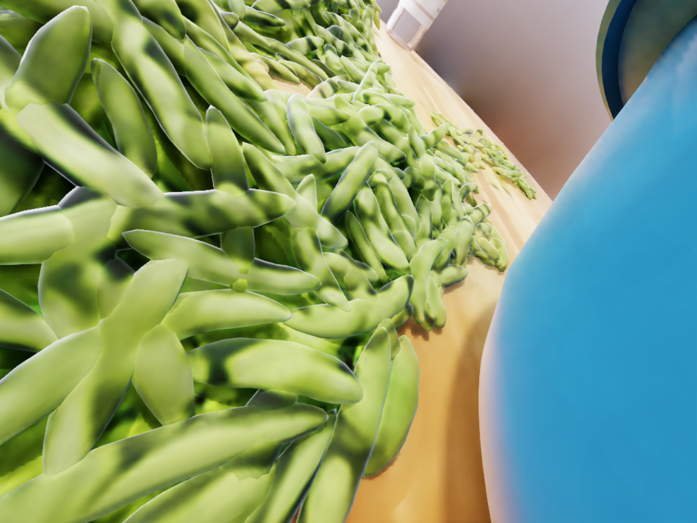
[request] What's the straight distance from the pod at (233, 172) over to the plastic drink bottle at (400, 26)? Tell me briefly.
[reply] Best guess: 74.4 centimetres.
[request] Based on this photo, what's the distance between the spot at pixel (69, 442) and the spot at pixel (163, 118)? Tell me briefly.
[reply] Looks like 6.9 centimetres.
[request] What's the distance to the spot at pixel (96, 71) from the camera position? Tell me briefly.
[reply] Roughly 6.8 centimetres.
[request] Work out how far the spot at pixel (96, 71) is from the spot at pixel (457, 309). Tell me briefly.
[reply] Just about 16.6 centimetres.
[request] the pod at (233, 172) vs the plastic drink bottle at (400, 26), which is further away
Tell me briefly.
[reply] The more distant is the plastic drink bottle.
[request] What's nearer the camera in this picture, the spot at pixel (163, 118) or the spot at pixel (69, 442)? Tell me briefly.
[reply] The spot at pixel (69, 442) is closest.
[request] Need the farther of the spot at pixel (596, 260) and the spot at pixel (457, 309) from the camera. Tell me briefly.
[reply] The spot at pixel (457, 309) is farther.
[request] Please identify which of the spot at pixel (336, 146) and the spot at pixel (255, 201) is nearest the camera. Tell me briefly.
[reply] The spot at pixel (255, 201) is closest.
